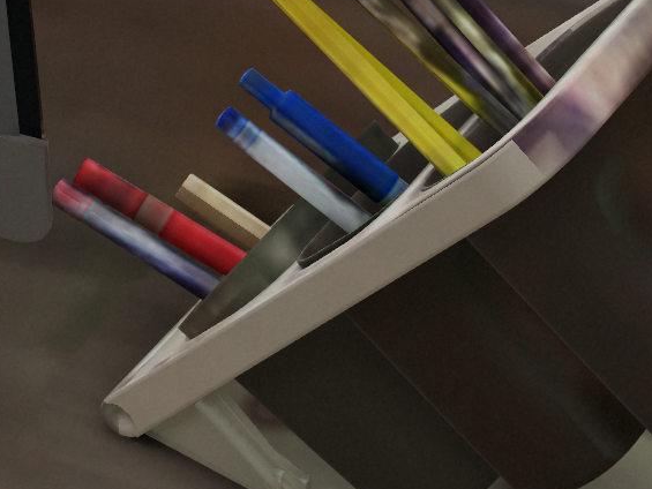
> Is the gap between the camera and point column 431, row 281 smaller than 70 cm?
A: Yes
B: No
B
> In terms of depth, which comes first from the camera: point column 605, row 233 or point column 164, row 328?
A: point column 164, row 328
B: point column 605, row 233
B
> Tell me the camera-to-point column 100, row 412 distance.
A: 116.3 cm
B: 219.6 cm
A
